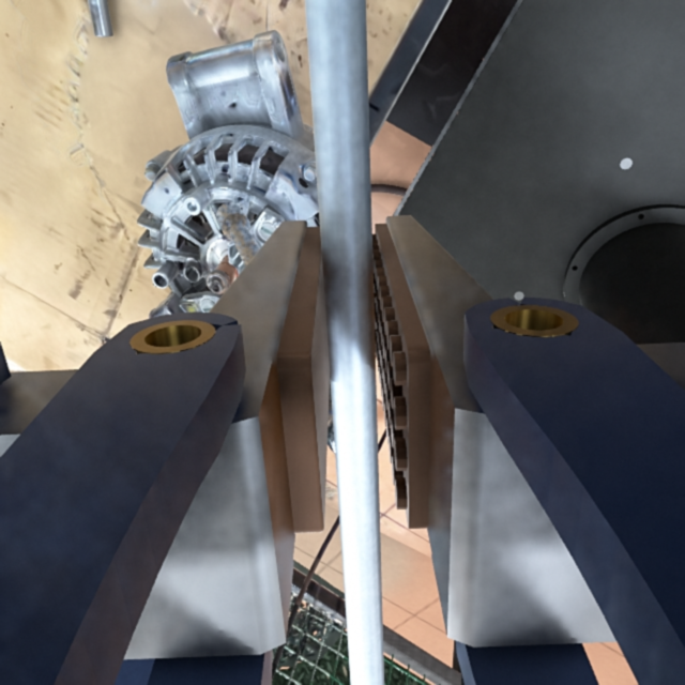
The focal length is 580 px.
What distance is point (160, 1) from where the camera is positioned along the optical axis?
1.226 ft

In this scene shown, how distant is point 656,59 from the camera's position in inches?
22.84

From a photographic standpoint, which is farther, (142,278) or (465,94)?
(465,94)

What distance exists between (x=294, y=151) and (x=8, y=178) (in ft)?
0.979

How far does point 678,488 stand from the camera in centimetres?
2.4

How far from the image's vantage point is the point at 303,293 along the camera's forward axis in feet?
0.217

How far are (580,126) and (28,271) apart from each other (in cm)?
57.5

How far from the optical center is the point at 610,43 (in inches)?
22.89

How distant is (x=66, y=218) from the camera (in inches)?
18.96

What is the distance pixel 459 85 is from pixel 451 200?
0.389 m

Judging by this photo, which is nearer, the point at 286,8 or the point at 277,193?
the point at 277,193

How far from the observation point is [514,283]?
74.2cm

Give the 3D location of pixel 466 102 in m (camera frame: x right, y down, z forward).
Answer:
(0.136, -0.264, 0.640)

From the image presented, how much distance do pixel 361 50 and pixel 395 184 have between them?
1.071 meters

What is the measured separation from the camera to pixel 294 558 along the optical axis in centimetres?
183.2

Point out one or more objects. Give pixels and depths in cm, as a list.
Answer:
- small metal cylinder (102, 10): 37.5 cm
- black cable (336, 526): 71.7 cm

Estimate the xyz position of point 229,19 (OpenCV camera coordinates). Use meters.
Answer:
(-0.072, -0.206, 0.370)

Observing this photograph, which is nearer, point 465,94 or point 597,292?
point 597,292
